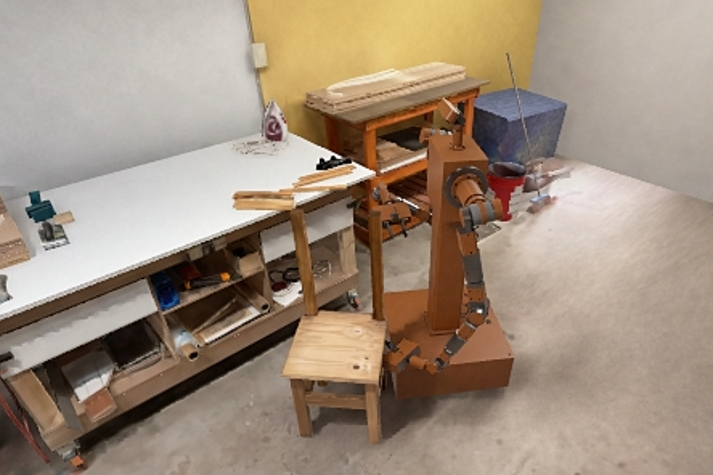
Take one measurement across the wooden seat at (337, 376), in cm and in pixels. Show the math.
True size ≈ 39.0 cm
Opposite edges: (281, 374), (381, 378)
Size in the image = √((381 − 281)² + (378 − 374)²) = 100 px
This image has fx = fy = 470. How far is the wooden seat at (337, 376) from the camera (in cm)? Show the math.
Distance = focal length × true size / size in the image = 470 × 39.0 / 100 = 183.3 cm
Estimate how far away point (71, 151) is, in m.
2.325
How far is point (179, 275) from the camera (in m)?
2.123
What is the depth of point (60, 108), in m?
2.220
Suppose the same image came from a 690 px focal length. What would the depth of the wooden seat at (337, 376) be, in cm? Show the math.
Distance = focal length × true size / size in the image = 690 × 39.0 / 100 = 269.1 cm
